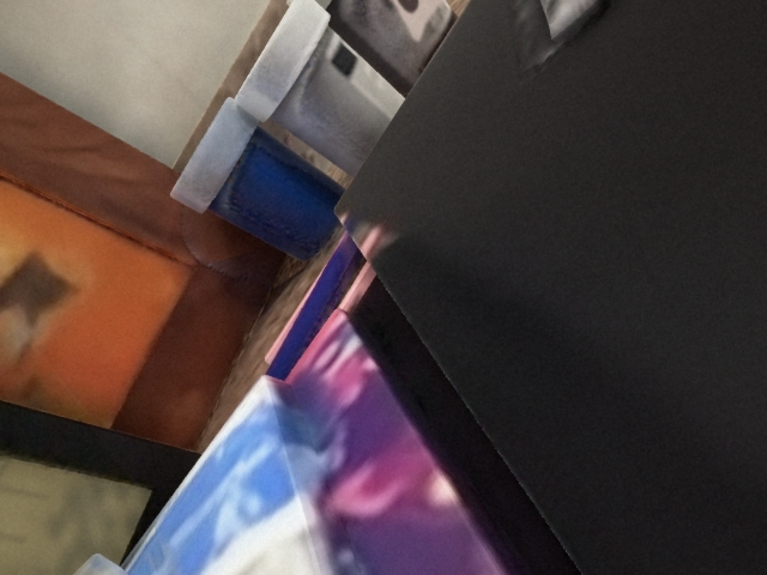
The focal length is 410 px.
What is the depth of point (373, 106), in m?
0.156
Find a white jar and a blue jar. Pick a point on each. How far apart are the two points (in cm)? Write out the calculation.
White jar: pixel (299, 72), depth ≈ 14.0 cm
Blue jar: pixel (288, 215), depth ≈ 17.2 cm
Difference in the image plane ≈ 4.5 cm
Depth difference = 17.2 - 14.0 = 3.2 cm
Straight-line distance = √(difference in the image plane² + depth difference²) = √(4.5² + 3.2²) = 5.5 cm
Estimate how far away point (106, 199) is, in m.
0.182
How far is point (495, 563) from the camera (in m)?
0.048
